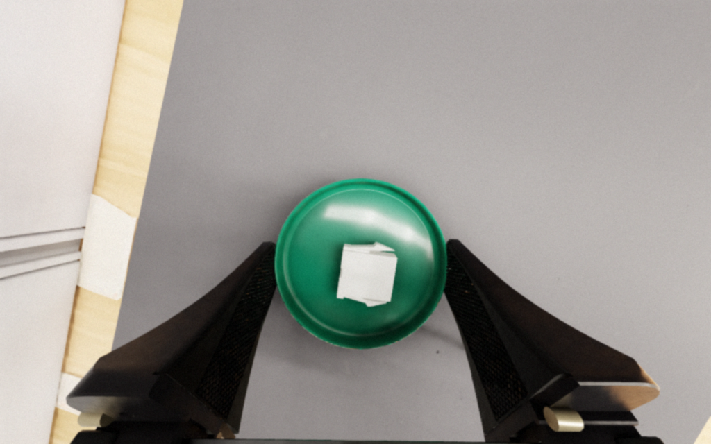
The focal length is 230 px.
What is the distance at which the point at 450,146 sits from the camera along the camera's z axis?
135 millimetres

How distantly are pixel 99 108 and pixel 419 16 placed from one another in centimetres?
19.2

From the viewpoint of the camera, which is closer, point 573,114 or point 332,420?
point 573,114

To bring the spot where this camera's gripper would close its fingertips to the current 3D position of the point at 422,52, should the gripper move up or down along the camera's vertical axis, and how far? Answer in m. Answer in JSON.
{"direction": "up", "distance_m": 0.113}

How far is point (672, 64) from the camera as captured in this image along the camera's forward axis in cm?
12.7

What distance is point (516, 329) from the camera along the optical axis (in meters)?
0.07

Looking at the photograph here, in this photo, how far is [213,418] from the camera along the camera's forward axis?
7.1 cm

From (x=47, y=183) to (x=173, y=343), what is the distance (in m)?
0.14

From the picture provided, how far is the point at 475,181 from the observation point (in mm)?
138

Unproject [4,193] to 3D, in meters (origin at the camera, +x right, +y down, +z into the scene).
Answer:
(-0.167, -0.013, 0.109)

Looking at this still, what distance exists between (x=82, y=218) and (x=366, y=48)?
20.2 centimetres

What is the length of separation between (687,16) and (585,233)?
12.6 cm

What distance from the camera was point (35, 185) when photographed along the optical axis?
4.67 inches

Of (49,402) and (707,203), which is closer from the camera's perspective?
(707,203)

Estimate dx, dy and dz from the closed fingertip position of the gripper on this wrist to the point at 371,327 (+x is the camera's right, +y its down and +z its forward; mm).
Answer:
(6, 40, 2)

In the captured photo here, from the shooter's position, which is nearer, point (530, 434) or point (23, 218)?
point (530, 434)

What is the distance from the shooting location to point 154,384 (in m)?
0.05

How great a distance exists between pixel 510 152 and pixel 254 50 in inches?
6.31

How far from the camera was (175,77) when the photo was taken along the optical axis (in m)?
0.14

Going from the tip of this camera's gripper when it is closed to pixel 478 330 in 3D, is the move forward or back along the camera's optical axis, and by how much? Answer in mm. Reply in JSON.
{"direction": "back", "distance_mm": 34}

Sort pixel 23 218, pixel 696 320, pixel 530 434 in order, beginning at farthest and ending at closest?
pixel 696 320 → pixel 23 218 → pixel 530 434

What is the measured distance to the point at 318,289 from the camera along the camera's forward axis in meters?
0.12

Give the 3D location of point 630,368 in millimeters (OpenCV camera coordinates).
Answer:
(63, 34, 52)

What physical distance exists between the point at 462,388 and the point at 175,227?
21.6 cm

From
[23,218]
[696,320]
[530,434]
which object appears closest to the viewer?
[530,434]

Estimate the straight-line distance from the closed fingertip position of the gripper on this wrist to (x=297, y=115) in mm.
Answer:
89

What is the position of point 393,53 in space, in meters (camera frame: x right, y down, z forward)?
(0.021, -0.096, 0.130)
